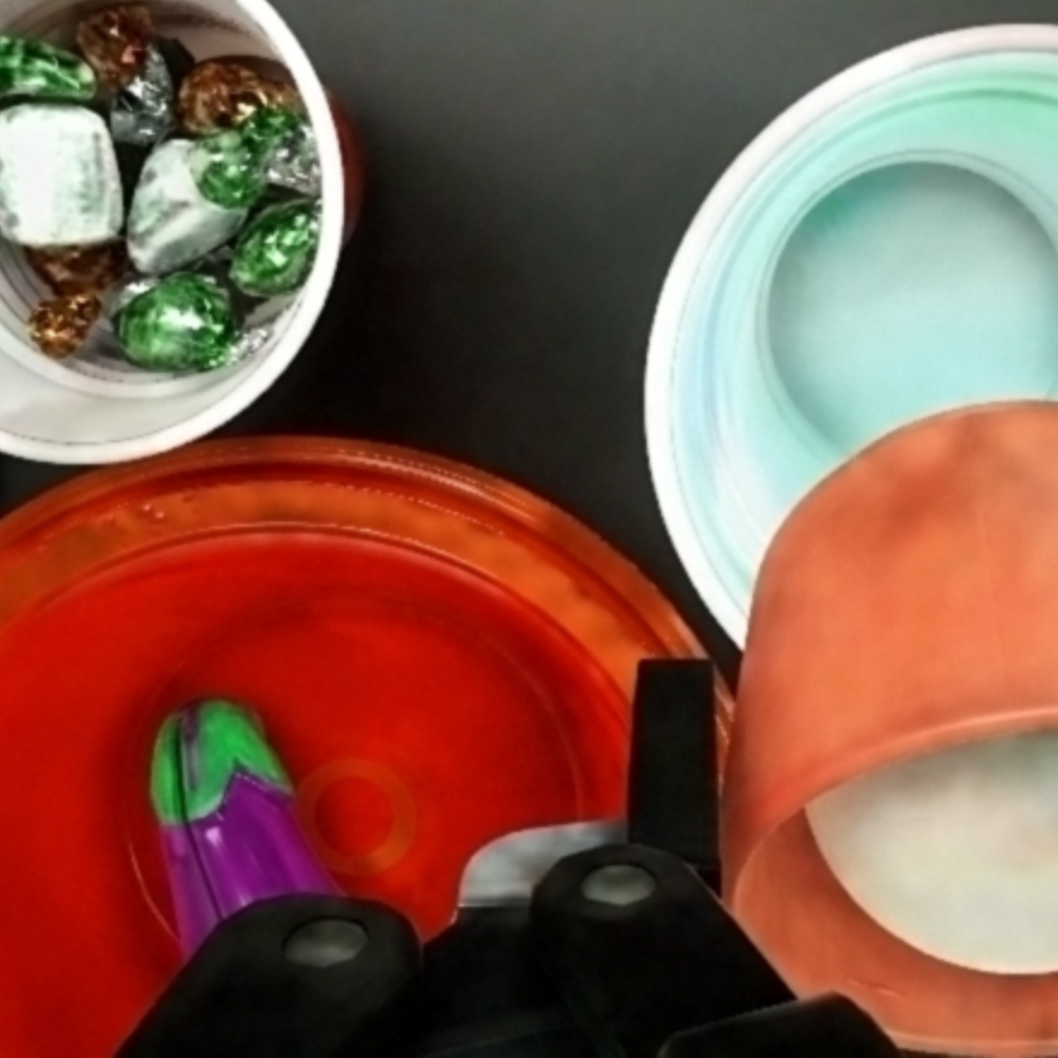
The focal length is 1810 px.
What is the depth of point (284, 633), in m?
0.375
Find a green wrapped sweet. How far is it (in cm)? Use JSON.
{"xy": [222, 169], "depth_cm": 28.3}
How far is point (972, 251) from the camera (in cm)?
35.7
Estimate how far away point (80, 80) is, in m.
0.285
